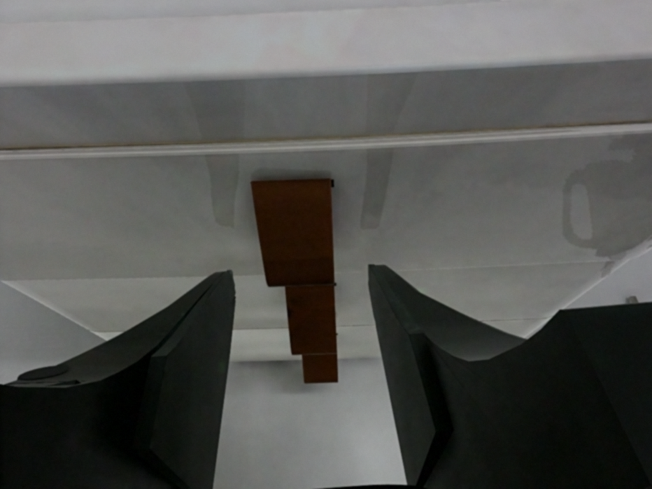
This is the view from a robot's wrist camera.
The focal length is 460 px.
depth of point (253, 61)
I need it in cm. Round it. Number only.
9

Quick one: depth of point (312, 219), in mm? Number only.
122

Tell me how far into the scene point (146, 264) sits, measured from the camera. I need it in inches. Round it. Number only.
6

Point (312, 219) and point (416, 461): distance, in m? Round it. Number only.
0.06

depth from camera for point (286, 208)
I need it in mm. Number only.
120

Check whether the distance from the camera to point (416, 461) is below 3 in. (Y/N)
N

